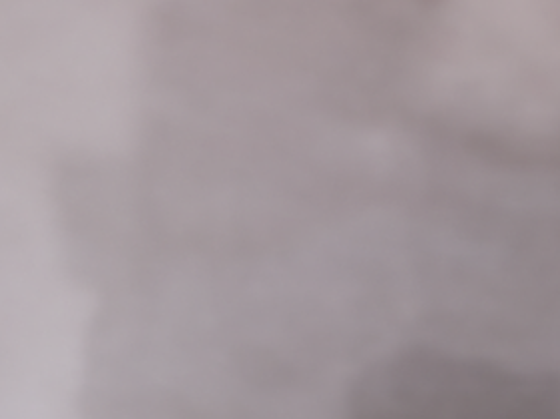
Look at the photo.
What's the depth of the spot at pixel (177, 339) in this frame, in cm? 28.7
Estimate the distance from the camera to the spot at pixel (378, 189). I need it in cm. 24.8
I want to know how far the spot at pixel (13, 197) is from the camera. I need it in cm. 29.7
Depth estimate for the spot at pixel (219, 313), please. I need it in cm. 27.9
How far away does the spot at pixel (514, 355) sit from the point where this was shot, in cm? 24.8
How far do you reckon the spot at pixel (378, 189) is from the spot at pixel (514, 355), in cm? 8.5
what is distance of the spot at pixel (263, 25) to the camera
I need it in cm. 24.9
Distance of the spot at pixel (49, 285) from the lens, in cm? 29.9
